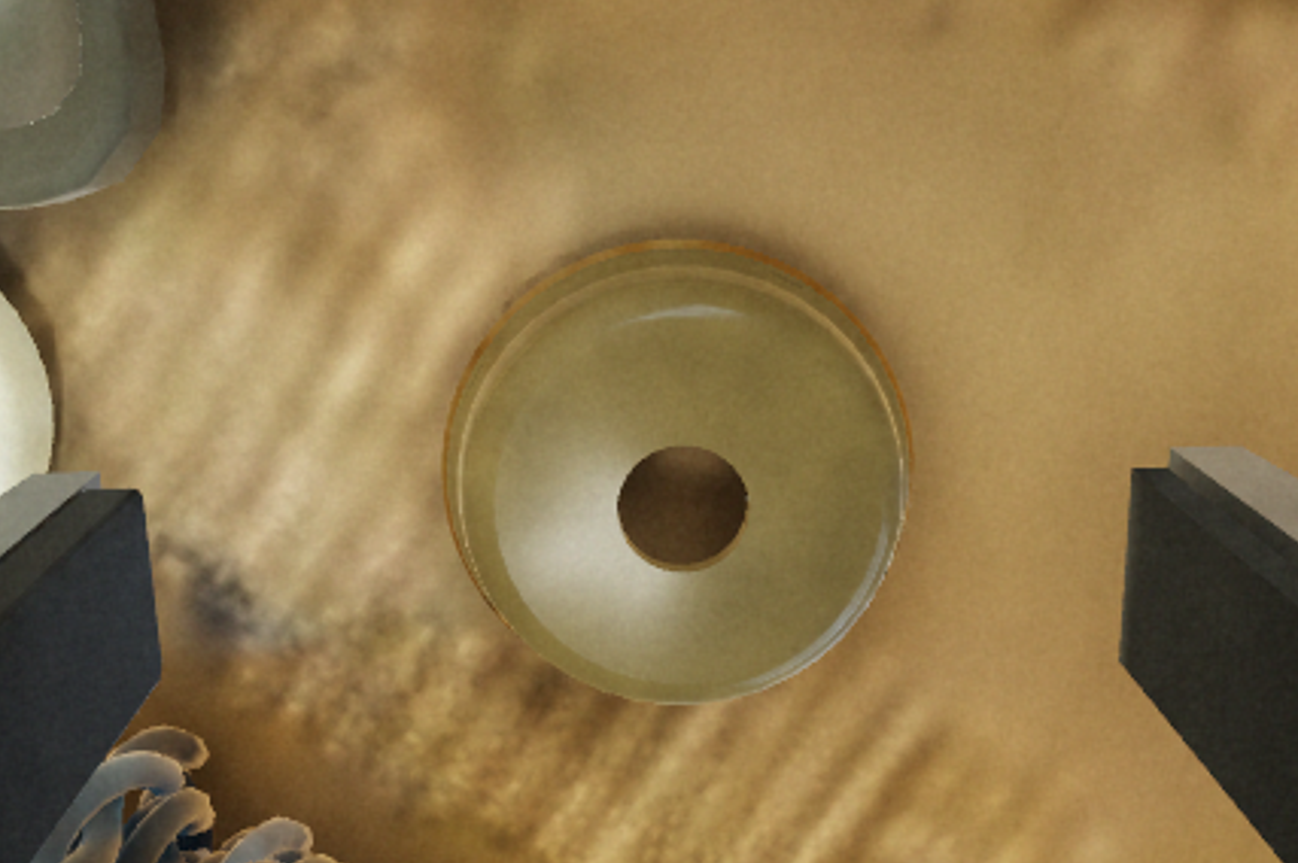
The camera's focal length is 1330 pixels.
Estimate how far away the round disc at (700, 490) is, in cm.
11.7
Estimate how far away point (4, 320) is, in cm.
12.1
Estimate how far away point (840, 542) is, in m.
0.114
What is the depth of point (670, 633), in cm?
11.5
